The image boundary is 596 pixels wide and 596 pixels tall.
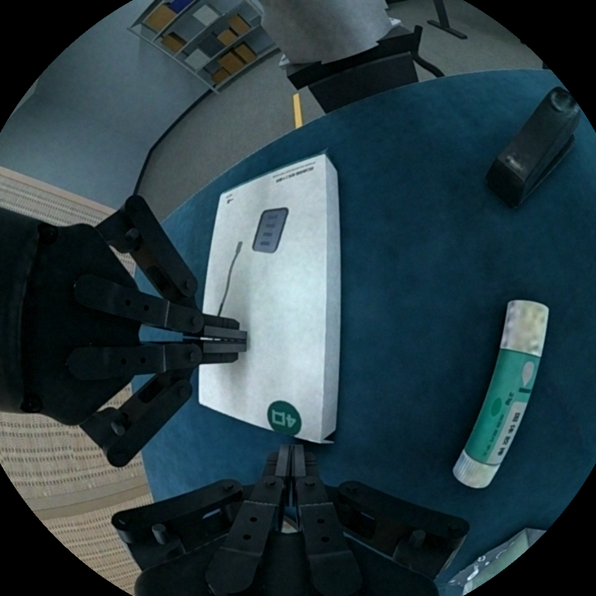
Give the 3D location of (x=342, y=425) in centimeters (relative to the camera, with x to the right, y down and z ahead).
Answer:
(2.8, 7.9, 12.9)

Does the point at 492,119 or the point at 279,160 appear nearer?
the point at 492,119

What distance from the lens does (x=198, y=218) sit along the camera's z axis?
0.255m

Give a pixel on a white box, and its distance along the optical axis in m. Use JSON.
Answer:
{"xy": [267, 225], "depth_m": 0.159}

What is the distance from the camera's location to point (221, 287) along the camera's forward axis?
0.172m

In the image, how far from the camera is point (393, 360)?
12.2 centimetres

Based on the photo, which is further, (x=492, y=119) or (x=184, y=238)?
(x=184, y=238)

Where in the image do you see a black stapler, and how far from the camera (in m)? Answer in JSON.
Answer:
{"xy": [521, 172], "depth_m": 0.071}

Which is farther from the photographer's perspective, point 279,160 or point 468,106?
point 279,160

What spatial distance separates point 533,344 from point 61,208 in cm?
110.5

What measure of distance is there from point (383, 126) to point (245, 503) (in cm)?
25.0

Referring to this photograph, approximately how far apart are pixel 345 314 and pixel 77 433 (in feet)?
2.625

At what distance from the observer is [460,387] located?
99mm

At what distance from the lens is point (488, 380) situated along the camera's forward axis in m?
0.091

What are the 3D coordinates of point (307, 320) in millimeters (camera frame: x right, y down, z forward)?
(5, 13, 130)

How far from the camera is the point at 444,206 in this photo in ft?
0.389

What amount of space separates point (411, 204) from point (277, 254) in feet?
0.307

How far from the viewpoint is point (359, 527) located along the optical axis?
6.4 cm

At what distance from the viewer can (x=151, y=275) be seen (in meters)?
0.109
